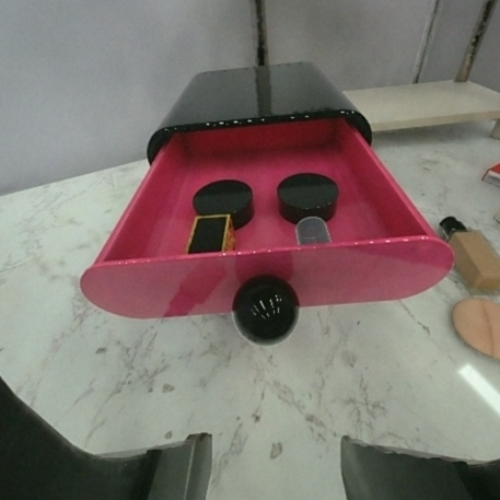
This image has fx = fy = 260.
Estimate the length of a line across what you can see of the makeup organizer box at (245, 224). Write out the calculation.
True size ~ 20.5 cm
Endpoints: (111, 312), (371, 142)
Size in the image = sqrt((371 - 111)**2 + (312 - 142)**2) = 311 px
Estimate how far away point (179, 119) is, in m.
0.218
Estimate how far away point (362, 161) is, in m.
0.203
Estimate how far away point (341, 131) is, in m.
0.251
